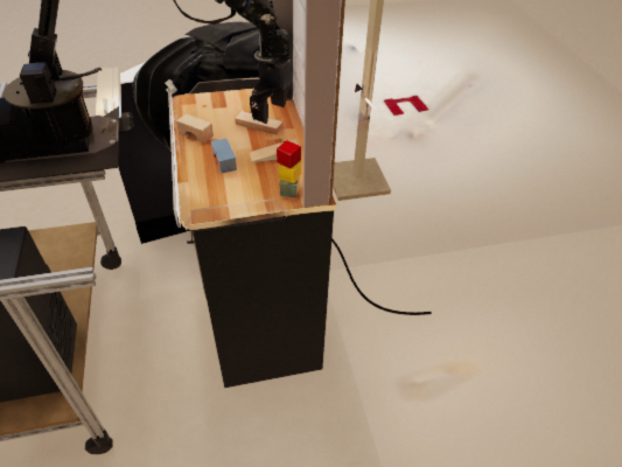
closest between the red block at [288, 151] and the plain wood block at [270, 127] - the red block
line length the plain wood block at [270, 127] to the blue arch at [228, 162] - 13.8 cm
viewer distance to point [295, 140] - 95.4 cm
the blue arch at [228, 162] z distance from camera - 90.4 cm
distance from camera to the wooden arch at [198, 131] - 96.3 cm
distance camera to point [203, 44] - 126.9 cm
